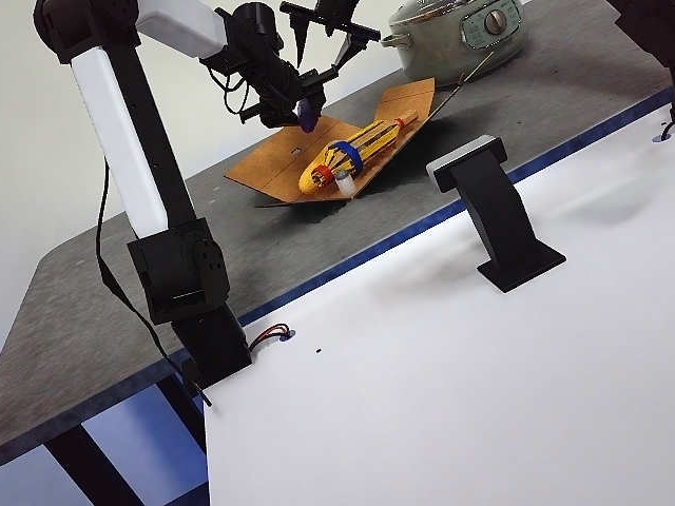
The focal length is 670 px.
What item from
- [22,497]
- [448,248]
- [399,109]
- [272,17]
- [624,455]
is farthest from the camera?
[22,497]

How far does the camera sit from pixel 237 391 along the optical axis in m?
0.670

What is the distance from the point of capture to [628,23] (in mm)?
729

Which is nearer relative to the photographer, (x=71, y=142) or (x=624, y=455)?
(x=624, y=455)

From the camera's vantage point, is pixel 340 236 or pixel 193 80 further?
pixel 193 80

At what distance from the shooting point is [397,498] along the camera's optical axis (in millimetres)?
460

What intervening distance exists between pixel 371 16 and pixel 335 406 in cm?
113.4

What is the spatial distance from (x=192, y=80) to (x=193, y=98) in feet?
0.124

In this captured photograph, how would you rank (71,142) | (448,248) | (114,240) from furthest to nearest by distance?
(71,142) > (114,240) > (448,248)

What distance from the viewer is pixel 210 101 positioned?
4.823 ft

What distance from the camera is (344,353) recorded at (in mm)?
646

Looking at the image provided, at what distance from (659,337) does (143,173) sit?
468 millimetres

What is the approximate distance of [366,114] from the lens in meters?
1.343

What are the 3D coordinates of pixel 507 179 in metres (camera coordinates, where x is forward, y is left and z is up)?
(0.620, -0.157, 0.067)

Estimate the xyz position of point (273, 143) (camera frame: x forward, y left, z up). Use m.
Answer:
(1.189, 0.113, 0.193)

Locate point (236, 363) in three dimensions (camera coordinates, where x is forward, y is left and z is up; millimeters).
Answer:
(702, 105, -115)

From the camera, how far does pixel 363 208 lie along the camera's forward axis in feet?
3.091

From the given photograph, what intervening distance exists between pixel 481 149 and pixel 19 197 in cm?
114.5

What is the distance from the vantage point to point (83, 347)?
3.074ft

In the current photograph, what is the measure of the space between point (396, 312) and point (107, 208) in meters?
1.009

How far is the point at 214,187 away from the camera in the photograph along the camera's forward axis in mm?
1356

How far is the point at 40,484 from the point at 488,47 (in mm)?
1460

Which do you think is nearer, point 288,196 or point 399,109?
point 288,196
